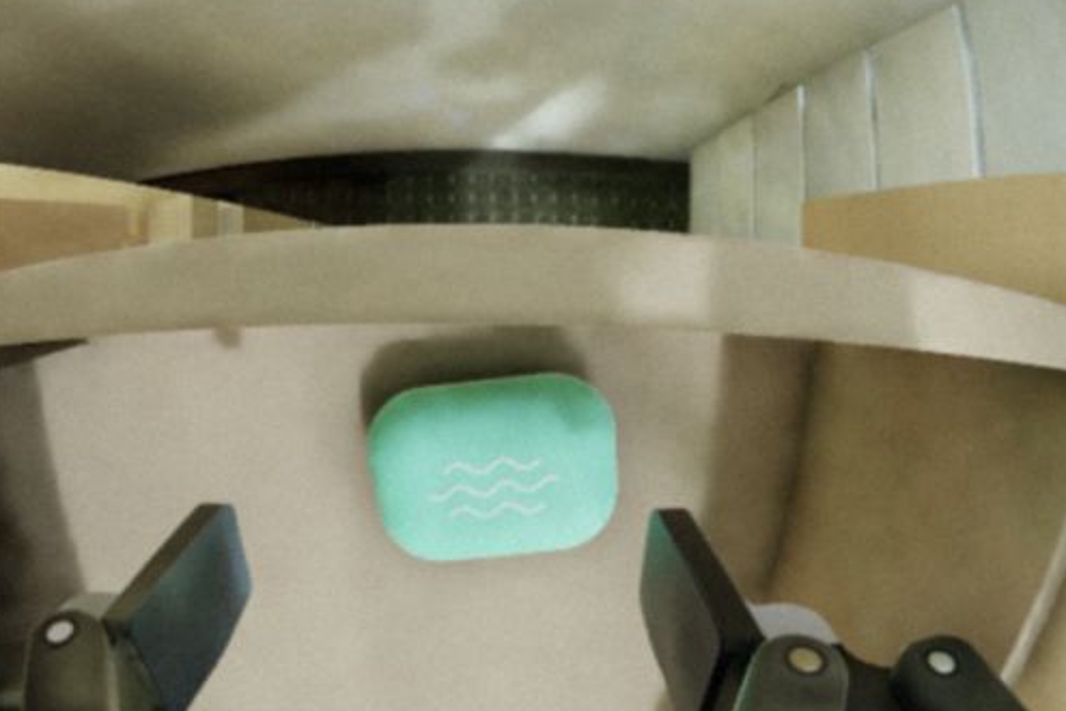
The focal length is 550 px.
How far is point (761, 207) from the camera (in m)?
0.336
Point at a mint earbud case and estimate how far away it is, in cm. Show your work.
Pixel: (509, 472)
Edge pixels: (372, 480), (615, 454)
Size in the image = √((615 - 372)² + (480 - 454)²) = 244 px
Real size ≈ 5.8 cm
Depth = focal length · real size / size in the image = 550 · 5.8 / 244 = 13.1 cm
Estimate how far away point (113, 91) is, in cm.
25.6
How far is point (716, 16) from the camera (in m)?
0.198
